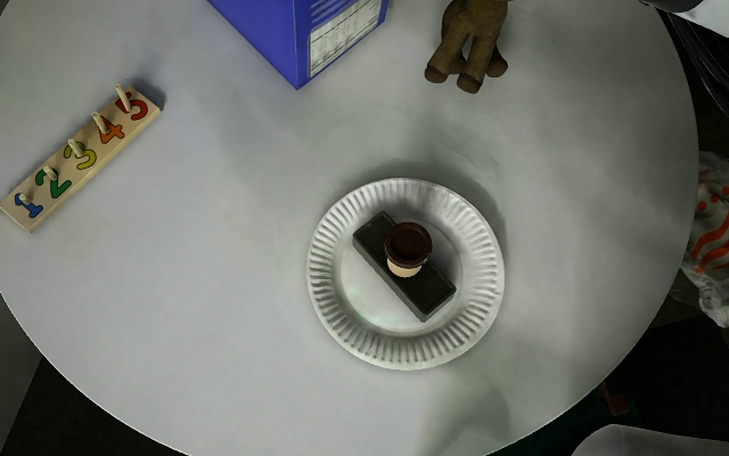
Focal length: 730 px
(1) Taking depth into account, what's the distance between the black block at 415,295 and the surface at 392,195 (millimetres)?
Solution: 133
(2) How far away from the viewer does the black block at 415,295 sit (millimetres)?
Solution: 805
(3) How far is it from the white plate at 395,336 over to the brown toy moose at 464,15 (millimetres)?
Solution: 378
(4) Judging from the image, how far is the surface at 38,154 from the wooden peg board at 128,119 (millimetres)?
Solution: 114
